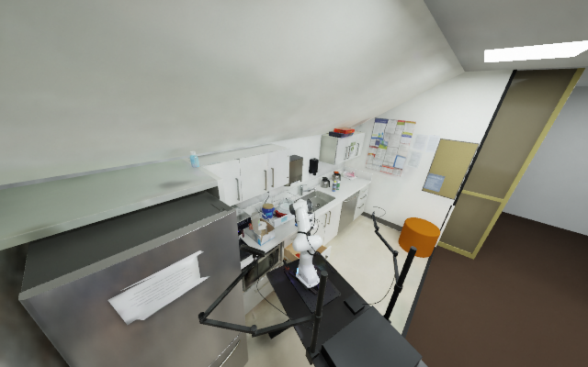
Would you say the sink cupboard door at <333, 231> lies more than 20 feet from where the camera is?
no
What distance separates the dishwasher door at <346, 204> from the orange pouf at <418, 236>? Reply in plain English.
Best guess: 4.0 feet.
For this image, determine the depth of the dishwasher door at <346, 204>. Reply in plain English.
Depth: 10.7 feet.
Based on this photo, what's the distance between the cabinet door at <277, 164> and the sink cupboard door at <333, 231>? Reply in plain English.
The distance is about 5.7 feet.
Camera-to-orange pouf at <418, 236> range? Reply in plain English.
It's roughly 9.8 feet from the lens.
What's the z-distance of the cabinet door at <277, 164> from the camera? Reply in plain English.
It's about 7.0 feet away.
